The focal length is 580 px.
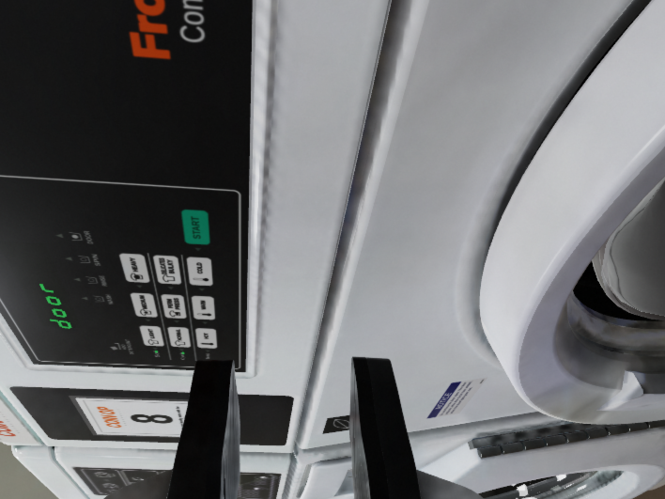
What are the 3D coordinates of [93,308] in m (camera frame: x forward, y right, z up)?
(0.303, -0.128, -0.032)

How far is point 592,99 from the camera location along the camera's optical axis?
213 millimetres

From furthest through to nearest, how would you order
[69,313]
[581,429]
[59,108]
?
[581,429] > [69,313] > [59,108]

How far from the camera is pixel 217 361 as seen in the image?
0.351ft

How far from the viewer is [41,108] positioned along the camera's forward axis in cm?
19.7

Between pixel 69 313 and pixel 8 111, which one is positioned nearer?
pixel 8 111

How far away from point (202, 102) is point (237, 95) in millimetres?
13

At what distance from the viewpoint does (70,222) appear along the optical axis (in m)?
0.25

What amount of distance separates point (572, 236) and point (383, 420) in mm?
165

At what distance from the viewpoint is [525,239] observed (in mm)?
260

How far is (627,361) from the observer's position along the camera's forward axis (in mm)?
428

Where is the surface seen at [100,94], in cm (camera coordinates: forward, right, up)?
(19.4, -7.9, 5.3)

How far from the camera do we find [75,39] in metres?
0.18

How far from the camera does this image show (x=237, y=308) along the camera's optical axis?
0.31 metres

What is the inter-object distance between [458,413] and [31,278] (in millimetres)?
373

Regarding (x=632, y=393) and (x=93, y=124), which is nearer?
(x=93, y=124)

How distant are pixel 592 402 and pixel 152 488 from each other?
40.9 centimetres
